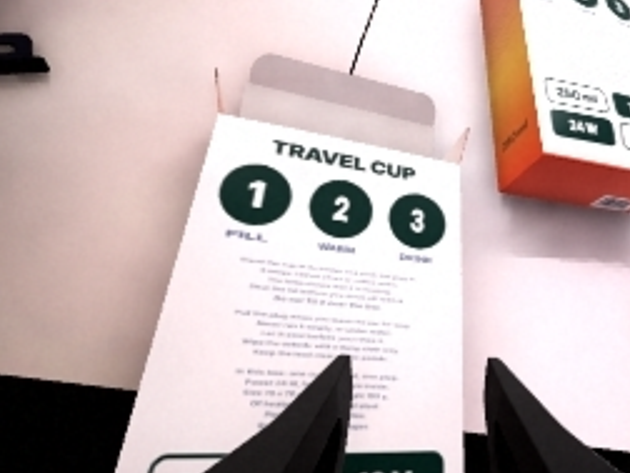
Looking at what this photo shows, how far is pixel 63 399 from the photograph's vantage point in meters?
0.20

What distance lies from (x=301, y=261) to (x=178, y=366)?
0.179 ft

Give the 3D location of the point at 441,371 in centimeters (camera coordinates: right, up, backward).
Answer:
(5.6, -5.5, -16.0)

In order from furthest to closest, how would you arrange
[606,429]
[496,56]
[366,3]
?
[366,3] > [496,56] > [606,429]

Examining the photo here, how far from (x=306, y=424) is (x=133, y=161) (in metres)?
0.20

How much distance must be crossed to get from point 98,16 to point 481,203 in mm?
254

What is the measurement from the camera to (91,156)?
24.0 cm

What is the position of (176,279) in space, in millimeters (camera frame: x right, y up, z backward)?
(-44, -14, -168)

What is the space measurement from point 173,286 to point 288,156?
0.228 ft

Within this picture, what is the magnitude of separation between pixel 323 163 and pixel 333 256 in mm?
44

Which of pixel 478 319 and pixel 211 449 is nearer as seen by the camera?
pixel 211 449

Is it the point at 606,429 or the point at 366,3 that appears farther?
the point at 366,3

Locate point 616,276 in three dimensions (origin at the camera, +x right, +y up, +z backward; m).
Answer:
(0.216, -0.029, -0.239)

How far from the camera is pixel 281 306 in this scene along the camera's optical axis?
167mm

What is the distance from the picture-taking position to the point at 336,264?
174 mm

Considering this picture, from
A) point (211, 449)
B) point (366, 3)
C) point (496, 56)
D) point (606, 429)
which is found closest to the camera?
point (211, 449)

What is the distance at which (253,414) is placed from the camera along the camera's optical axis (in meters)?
0.15

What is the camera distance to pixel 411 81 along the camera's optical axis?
278 mm

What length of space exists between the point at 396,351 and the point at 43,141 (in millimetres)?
201

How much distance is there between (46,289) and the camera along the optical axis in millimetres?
218

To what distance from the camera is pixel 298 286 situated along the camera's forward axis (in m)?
0.17

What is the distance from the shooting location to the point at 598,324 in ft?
0.74
